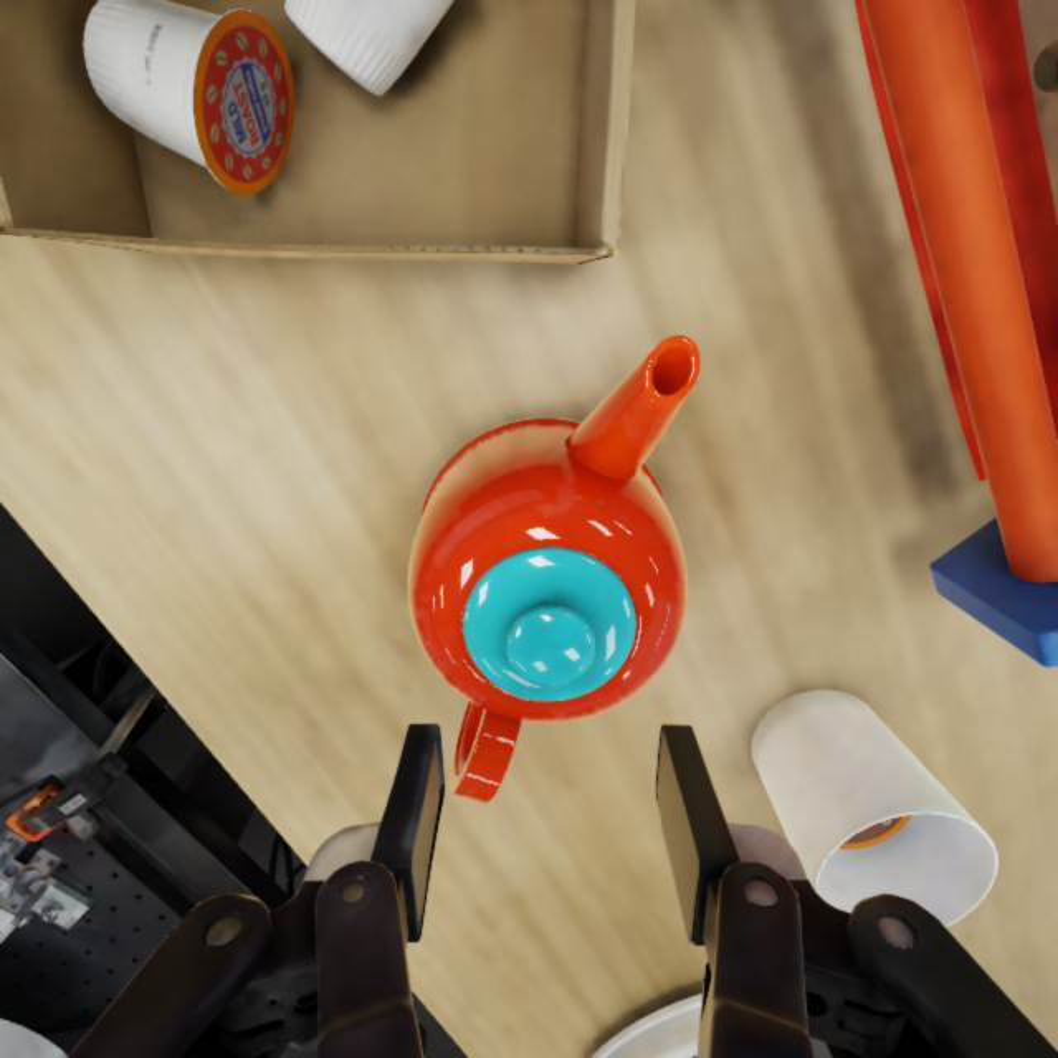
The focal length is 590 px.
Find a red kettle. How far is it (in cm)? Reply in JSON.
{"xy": [595, 476], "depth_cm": 19.1}
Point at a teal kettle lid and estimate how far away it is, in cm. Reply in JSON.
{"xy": [554, 595], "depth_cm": 18.5}
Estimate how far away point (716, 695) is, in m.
0.30
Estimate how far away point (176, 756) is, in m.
1.33
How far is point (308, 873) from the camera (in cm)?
10.3
